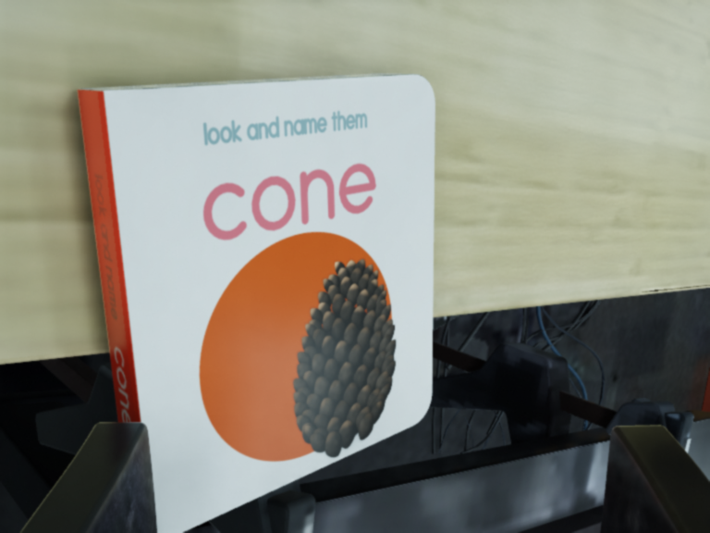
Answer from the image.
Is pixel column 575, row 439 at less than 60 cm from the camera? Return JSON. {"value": true}
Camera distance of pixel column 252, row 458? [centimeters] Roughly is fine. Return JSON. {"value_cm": 18}
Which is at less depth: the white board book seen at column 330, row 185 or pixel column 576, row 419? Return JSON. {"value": "white board book seen at column 330, row 185"}
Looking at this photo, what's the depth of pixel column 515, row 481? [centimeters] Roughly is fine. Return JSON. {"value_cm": 38}
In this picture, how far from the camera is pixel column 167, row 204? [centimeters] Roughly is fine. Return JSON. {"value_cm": 15}
